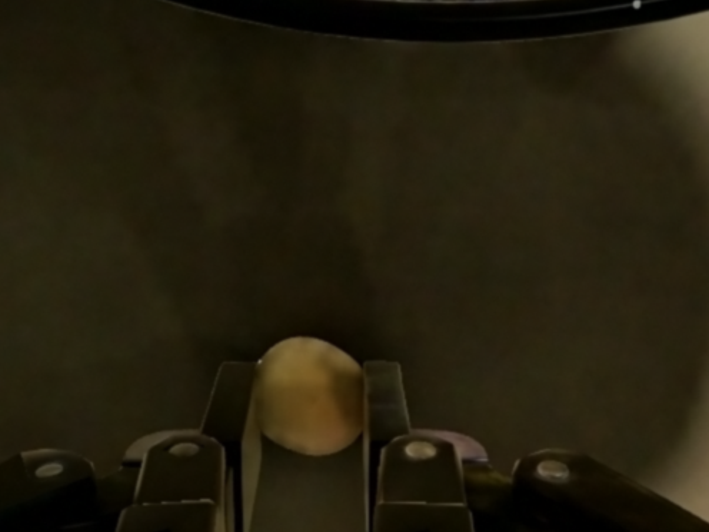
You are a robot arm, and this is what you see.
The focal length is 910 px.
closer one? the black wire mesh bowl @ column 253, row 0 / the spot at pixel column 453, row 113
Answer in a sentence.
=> The black wire mesh bowl @ column 253, row 0 is in front.
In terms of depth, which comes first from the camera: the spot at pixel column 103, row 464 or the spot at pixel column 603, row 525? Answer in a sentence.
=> The closer one is the spot at pixel column 603, row 525.
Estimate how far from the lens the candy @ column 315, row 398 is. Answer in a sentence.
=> The candy @ column 315, row 398 sits about 6.8 in away.
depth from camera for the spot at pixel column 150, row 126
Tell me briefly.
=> Looks like 6.9 in.
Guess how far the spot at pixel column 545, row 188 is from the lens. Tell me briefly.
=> 7.0 in, roughly.
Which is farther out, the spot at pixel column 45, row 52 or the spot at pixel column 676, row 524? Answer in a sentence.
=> The spot at pixel column 45, row 52 is further away.
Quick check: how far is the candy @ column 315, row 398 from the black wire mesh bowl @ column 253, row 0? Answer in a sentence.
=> It comes to 4.4 in.
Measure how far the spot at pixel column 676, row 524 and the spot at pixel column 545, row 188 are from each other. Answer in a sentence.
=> It comes to 3.2 in.
